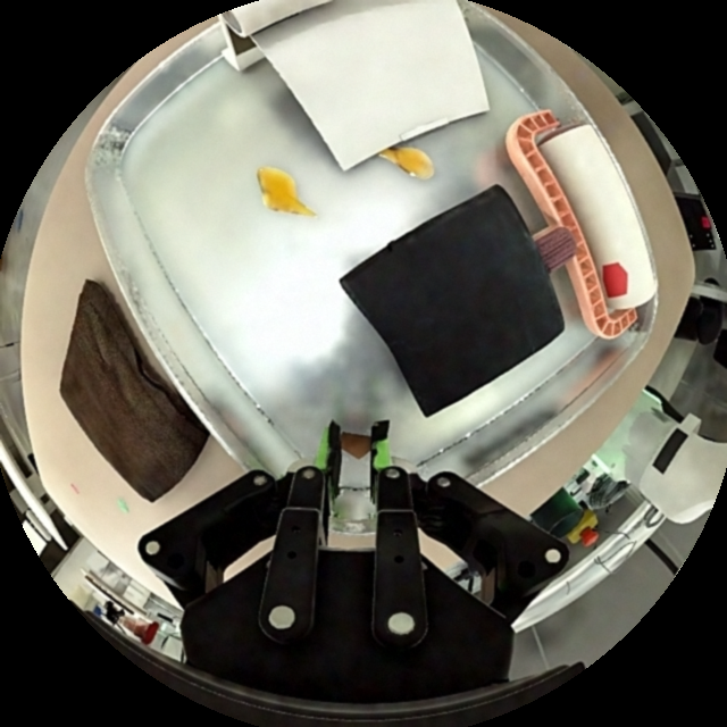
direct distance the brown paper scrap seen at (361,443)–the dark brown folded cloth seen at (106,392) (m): 0.206
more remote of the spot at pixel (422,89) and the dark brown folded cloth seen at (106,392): dark brown folded cloth seen at (106,392)
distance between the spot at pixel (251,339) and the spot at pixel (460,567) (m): 0.627
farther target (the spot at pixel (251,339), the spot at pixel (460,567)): spot at pixel (460,567)
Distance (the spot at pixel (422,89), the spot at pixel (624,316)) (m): 0.170
